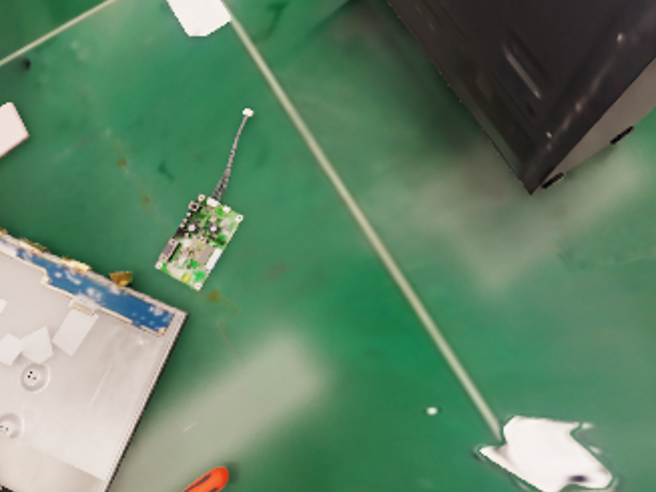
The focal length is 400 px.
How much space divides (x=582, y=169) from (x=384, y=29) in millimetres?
361

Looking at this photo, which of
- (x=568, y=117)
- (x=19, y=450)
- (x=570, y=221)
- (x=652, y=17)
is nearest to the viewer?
(x=652, y=17)

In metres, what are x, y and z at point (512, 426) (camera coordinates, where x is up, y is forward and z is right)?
(-0.221, 0.451, 0.236)

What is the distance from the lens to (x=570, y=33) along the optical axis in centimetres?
25.3

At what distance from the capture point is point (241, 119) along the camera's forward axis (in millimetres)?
621

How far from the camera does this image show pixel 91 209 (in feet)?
2.158

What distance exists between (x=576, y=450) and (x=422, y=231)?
332 millimetres

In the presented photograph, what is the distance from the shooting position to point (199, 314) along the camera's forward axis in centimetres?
59.0

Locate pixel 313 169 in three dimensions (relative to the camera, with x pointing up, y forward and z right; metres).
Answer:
(0.110, 0.579, -0.001)

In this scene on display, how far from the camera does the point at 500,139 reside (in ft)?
1.565

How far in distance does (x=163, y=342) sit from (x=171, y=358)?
24mm

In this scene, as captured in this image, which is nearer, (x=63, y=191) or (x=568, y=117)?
(x=568, y=117)

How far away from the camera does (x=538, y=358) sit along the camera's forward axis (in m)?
0.458

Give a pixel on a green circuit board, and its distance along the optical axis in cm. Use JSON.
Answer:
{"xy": [195, 246], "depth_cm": 60.2}

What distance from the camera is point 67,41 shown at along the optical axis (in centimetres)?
71.9

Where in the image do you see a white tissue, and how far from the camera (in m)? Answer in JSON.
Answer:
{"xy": [534, 450], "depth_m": 0.439}

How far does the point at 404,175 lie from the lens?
542 mm

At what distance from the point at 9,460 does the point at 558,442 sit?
674 millimetres

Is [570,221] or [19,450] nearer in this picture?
[570,221]
